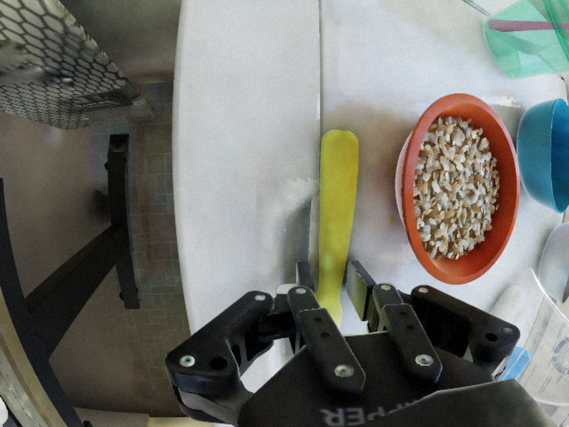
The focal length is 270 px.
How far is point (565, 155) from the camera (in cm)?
18.4
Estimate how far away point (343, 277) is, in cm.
16.9
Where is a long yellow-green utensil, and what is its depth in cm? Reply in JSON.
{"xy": [331, 240], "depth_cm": 15.6}
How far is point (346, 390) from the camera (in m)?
0.060
